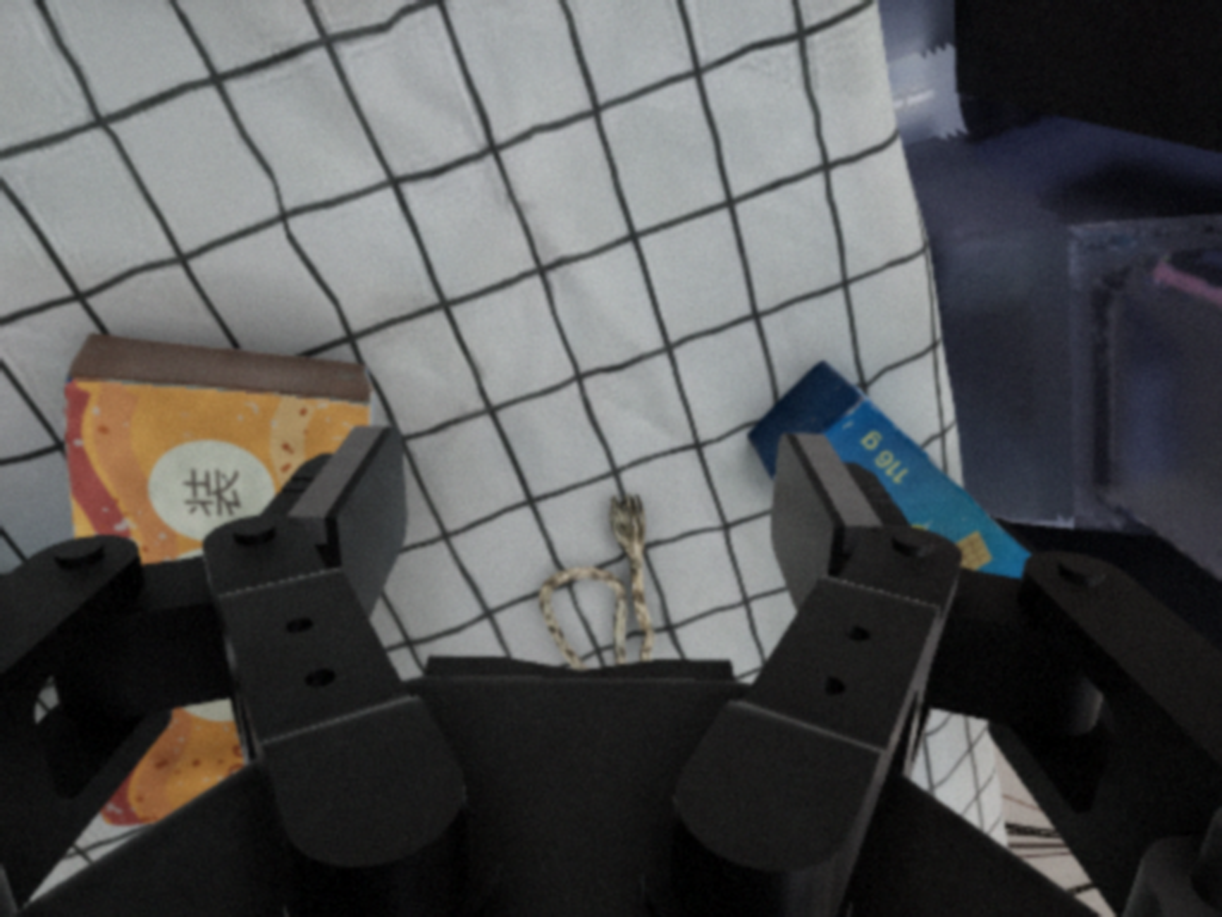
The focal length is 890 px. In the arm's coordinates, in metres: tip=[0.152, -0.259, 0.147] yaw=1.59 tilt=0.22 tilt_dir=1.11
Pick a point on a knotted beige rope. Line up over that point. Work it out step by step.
Knotted beige rope: at (569, 653)
Where the gripper would land: (497, 215)
Gap right in the picture ≈ 0.025 m
Gap up in the picture ≈ -0.206 m
Picture right, in the arm's axes = (cos(yaw), sin(yaw)) = (cos(1.59), sin(1.59)) = (-0.019, 1.000)
Picture up, in the arm's axes = (-sin(yaw), cos(yaw)) = (-1.000, -0.019)
Move = gap right × picture right + gap up × picture up = 0.025 × (-0.019, 1.000) + (-0.206) × (-1.000, -0.019) = (0.206, 0.029) m
Goal = tip + move = (0.152, -0.259) + (0.206, 0.029) = (0.358, -0.230) m
Distance to move = √(0.206² + 0.029²) = 0.208 m
Lined up before moving (within 0.02 m)? 0.208 ≥ 0.02, so no
